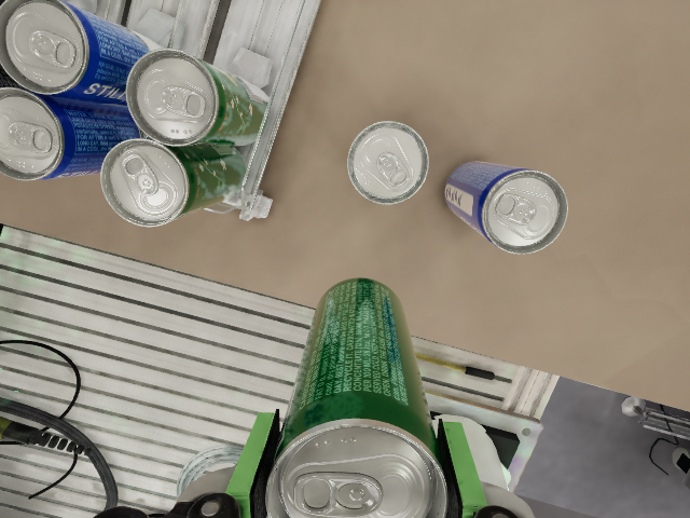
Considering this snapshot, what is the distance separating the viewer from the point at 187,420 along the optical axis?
62.3 centimetres

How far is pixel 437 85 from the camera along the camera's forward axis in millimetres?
366

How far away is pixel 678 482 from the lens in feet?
4.88

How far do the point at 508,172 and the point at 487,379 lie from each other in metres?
0.39

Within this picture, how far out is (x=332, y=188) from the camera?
0.39 m

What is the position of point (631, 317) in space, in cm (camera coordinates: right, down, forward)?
(27.9, 5.7, 41.0)

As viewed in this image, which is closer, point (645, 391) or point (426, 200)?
point (426, 200)

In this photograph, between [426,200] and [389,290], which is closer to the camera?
[389,290]

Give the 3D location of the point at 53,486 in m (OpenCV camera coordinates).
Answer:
(-0.432, 0.337, 0.652)

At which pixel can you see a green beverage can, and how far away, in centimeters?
[383, 441], 12.0 centimeters

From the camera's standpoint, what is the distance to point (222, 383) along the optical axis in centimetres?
60.8

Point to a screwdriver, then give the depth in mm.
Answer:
[422,356], 572 mm

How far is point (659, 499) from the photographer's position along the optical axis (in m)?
1.51

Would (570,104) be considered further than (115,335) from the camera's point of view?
No

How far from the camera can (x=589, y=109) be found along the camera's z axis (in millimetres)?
364

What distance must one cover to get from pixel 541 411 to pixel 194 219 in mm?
522

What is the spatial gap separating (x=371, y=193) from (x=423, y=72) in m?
0.15

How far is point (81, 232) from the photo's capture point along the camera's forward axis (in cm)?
41.6

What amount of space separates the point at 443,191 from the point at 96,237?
33.0cm
